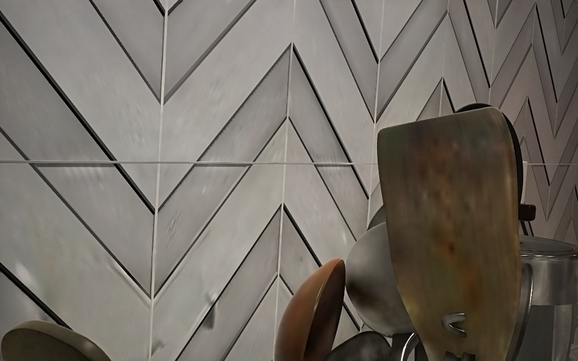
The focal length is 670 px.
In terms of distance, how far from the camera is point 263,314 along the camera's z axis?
618 mm

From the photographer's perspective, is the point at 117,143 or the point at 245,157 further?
the point at 245,157

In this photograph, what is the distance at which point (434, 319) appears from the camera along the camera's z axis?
0.288m

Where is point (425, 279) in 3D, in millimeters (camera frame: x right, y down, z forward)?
(59, 43, 289)

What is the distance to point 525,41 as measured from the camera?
3.451 ft

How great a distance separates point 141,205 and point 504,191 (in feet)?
1.000

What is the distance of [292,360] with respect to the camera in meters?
0.282

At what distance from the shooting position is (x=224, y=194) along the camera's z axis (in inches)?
22.31

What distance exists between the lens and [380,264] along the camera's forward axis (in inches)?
12.89

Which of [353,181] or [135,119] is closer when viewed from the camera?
[135,119]

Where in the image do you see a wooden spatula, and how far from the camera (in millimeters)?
(436, 193), 285 millimeters

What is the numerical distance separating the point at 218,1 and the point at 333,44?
158 mm

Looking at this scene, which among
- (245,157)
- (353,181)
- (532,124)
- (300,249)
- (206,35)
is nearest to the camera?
(206,35)

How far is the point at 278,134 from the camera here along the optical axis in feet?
2.007

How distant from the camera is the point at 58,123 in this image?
1.447 feet

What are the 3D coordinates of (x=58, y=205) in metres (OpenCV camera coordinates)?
(-0.153, 0.017, 0.444)

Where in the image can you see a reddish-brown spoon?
(307, 308)

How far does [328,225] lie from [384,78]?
7.18 inches

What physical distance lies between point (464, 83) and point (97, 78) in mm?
570
